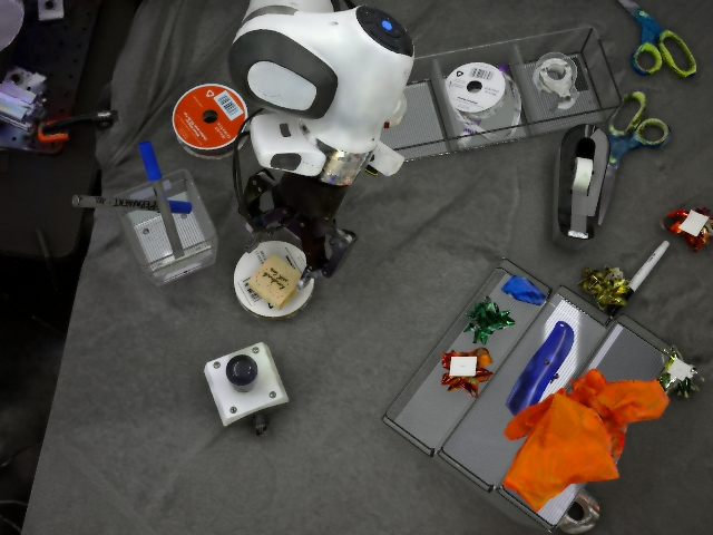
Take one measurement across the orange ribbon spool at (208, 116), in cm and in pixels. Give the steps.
True span ≈ 10.3 cm
Edges: (193, 155), (221, 84)
Span in the image = √((221 − 193)² + (155 − 84)²) = 76 px
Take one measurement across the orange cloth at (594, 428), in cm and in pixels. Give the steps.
True span ≈ 21.1 cm
Edges: (502, 483), (662, 389)
Span in the image = √((662 − 502)² + (483 − 389)²) = 186 px
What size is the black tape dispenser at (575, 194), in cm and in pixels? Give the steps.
True span ≈ 16.4 cm
Edges: (565, 248), (589, 123)
Span in the image = √((589 − 565)² + (248 − 123)²) = 127 px
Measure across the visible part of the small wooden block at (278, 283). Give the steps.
True span ≈ 5.3 cm
Edges: (259, 268), (293, 295)
Span in the image = √((293 − 259)² + (295 − 268)²) = 43 px
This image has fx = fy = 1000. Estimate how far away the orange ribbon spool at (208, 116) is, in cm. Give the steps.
Depth = focal length × true span / span in the image = 1000 × 10.3 / 76 = 135.5 cm
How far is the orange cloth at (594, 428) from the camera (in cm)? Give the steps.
Depth = focal length × true span / span in the image = 1000 × 21.1 / 186 = 113.4 cm
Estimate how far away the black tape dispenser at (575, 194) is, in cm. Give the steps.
Depth = focal length × true span / span in the image = 1000 × 16.4 / 127 = 129.1 cm
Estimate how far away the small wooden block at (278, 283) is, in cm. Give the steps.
Depth = focal length × true span / span in the image = 1000 × 5.3 / 43 = 123.3 cm
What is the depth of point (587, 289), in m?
1.27
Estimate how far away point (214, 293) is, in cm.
125.7
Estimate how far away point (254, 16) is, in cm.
100.1
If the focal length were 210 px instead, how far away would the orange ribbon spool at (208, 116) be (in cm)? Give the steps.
Depth = focal length × true span / span in the image = 210 × 10.3 / 76 = 28.5 cm
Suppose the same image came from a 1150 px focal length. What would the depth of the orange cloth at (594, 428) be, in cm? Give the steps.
Depth = focal length × true span / span in the image = 1150 × 21.1 / 186 = 130.5 cm
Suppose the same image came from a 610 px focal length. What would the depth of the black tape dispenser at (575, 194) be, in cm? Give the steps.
Depth = focal length × true span / span in the image = 610 × 16.4 / 127 = 78.8 cm
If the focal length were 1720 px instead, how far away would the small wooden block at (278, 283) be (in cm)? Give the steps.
Depth = focal length × true span / span in the image = 1720 × 5.3 / 43 = 212.0 cm
